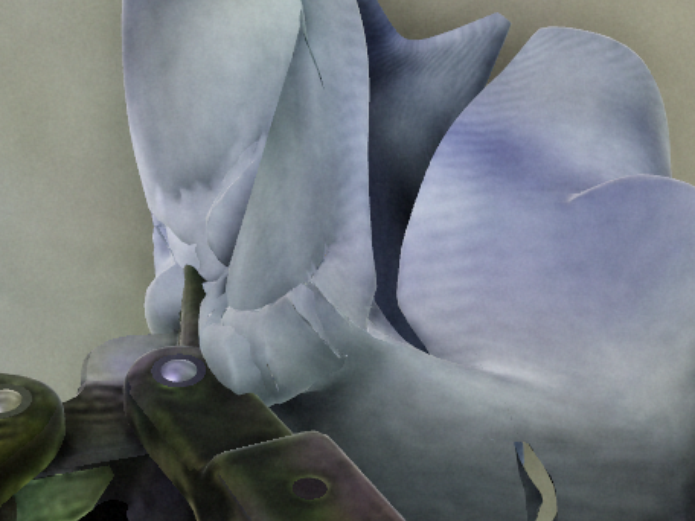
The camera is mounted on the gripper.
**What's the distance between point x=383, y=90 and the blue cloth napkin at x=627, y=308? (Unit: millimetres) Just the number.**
58

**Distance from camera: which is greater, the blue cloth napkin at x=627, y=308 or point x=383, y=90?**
point x=383, y=90

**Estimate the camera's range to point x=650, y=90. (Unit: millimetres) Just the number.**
163

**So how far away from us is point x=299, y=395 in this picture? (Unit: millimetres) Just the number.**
125

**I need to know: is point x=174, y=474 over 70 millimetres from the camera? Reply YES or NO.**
YES.

